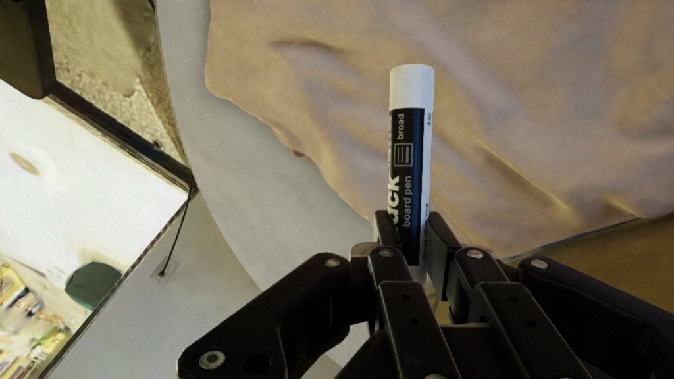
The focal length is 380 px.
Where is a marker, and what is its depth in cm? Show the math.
Pixel: (402, 194)
Edges: (388, 174), (430, 175)
Size in the image = sqrt((430 - 388)^2 + (175 - 174)^2) = 42 px
True size ≈ 1.7 cm
Distance from the camera = focal length * true size / size in the image = 380 * 1.7 / 42 = 15.4 cm
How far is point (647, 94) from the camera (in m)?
0.184
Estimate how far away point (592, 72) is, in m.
0.188
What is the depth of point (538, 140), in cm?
21.4
